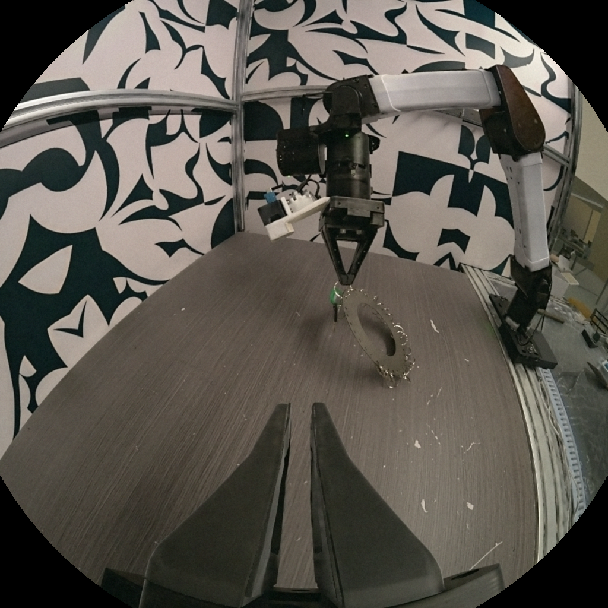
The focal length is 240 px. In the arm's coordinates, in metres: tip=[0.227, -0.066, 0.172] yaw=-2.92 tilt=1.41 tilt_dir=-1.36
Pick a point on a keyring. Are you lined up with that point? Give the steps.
Keyring: at (390, 364)
Going straight down, the gripper lands at: (295, 485)
Gap right in the image ≈ 0.114 m
Gap up in the image ≈ 0.139 m
Image right, in the arm's axes = (cos(yaw), sin(yaw)) = (cos(-2.92), sin(-2.92)) = (-0.976, -0.220)
Image up, in the arm's axes = (-sin(yaw), cos(yaw)) = (0.220, -0.976)
Move = gap right × image right + gap up × image up = 0.114 × (-0.976, -0.220) + 0.139 × (0.220, -0.976) = (-0.081, -0.161) m
Goal = tip + move = (0.227, -0.066) + (-0.081, -0.161) = (0.146, -0.227) m
Distance to move = √((-0.081)² + (-0.161)²) = 0.180 m
Lined up (within 0.02 m)? 0.180 ≥ 0.02, so no
